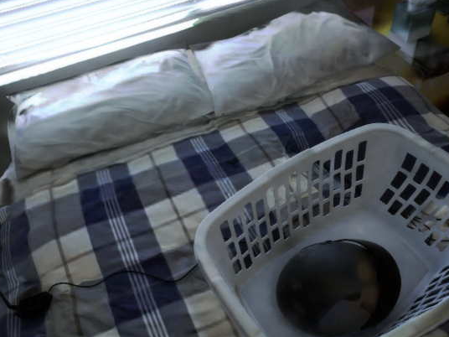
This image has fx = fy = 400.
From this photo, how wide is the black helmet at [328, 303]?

28 centimeters wide.

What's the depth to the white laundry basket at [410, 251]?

I'd say 104 centimeters.

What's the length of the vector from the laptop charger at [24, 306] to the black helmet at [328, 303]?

Around 73 centimeters.

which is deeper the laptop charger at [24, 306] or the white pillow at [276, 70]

The white pillow, by depth.

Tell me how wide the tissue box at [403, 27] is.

About 15 centimeters across.

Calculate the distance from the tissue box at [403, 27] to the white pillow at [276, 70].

57 centimeters or so.

